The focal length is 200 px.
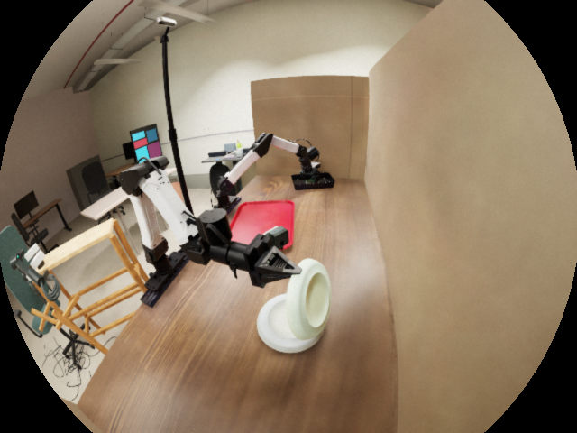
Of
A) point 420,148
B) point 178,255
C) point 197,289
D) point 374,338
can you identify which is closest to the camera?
point 420,148

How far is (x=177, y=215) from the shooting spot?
15.82 inches

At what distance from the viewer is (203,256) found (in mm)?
416

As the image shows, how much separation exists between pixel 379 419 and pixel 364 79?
155.1 centimetres

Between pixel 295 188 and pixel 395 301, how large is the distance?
89.2 cm

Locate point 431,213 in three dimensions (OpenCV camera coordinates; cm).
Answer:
(29.6, -0.7, 34.4)

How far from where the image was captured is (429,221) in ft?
1.149

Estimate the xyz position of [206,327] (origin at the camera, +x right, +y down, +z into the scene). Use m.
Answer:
(-0.235, 0.317, 0.478)

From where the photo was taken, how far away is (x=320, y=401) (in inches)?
11.87

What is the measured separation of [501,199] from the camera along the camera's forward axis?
0.141 m

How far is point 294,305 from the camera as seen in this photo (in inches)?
13.27

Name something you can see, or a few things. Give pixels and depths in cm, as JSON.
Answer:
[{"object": "white plate", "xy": [301, 305], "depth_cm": 34.5}, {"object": "black tray", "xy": [299, 186], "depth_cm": 121.4}]

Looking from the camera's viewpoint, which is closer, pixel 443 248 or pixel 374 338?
pixel 443 248

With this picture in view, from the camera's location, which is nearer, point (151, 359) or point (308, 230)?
point (151, 359)

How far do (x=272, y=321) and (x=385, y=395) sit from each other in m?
0.344

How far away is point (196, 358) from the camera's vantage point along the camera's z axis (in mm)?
393

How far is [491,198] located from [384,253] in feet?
1.828

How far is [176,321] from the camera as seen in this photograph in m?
0.487
